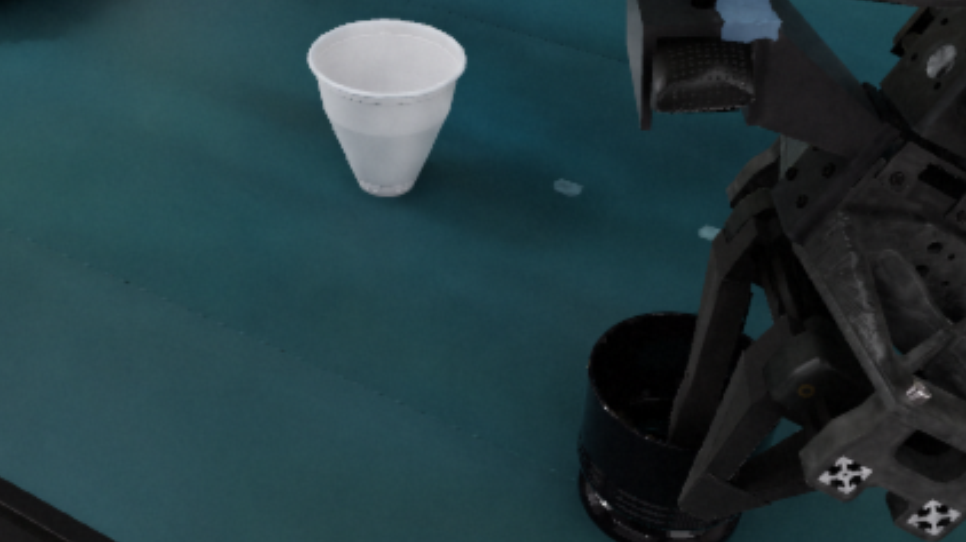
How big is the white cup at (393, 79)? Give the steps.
Real size ≈ 8.2 cm
Opposite edges: (373, 20), (423, 163)
Size in the image = √((423 − 373)² + (163 − 20)²) = 151 px
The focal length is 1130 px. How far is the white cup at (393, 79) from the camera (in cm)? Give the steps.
Depth = focal length × real size / size in the image = 1130 × 8.2 / 151 = 61.4 cm
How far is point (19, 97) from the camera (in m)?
0.684
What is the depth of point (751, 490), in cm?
36.8
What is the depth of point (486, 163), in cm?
64.7
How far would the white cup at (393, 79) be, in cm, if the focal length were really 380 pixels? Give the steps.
Depth = focal length × real size / size in the image = 380 × 8.2 / 151 = 20.6 cm
